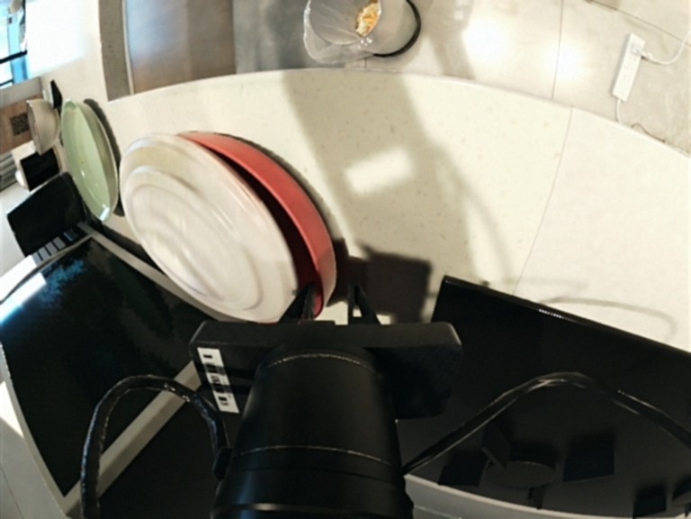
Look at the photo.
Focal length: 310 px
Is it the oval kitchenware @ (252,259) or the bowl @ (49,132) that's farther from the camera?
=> The bowl.
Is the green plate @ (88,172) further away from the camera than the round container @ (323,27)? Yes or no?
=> No.
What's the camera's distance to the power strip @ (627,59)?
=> Approximately 45.8 centimeters.
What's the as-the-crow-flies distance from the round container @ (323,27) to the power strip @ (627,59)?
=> Approximately 86.2 centimeters.
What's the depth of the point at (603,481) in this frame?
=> Approximately 22.1 centimeters.
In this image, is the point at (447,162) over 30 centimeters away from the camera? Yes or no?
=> No.
